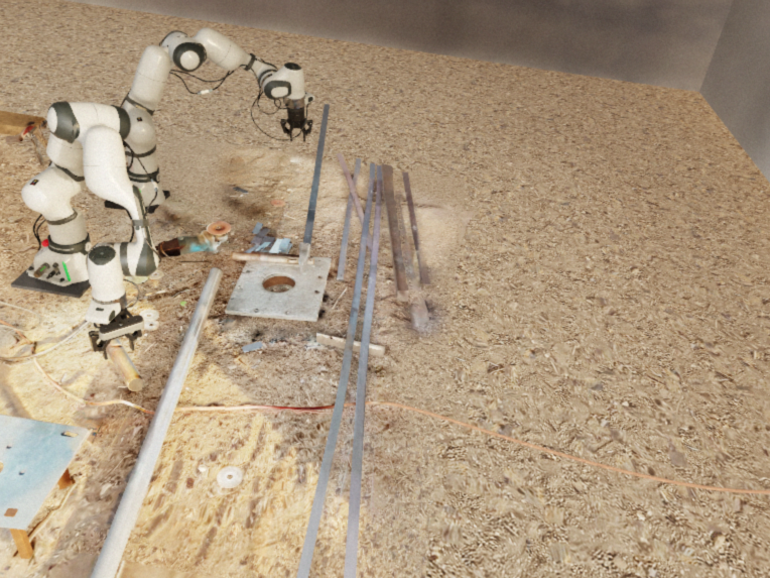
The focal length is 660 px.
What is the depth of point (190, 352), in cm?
201.4
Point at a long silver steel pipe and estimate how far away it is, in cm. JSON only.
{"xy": [170, 397], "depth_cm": 185.2}
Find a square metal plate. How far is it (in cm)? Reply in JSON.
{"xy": [16, 495], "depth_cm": 144.2}
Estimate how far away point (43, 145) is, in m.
3.032
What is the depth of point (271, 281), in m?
2.357
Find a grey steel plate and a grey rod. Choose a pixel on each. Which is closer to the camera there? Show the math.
Grey steel plate: pixel (292, 304), depth ≈ 219.0 cm
Grey rod: pixel (308, 558), depth ≈ 151.4 cm
Comparison: 151.4 < 219.0
Closer to the camera: grey rod
